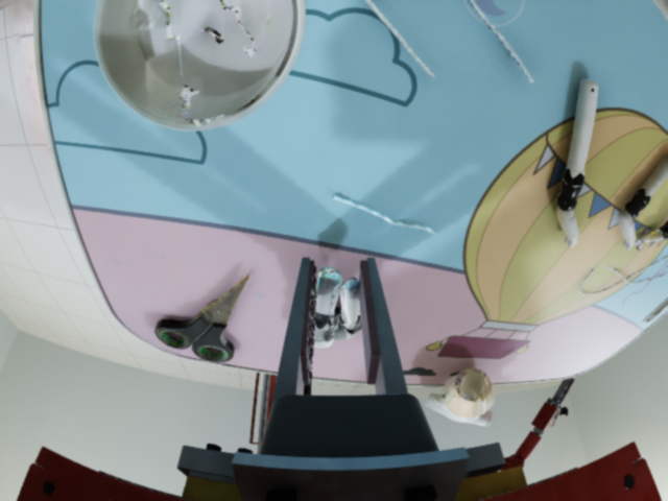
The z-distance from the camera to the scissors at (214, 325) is 7.6in.
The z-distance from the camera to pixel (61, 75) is 3.1in.
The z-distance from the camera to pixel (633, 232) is 5.0in.
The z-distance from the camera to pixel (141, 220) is 5.4in.
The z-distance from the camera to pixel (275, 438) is 1.4in.
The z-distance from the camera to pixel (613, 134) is 3.9in.
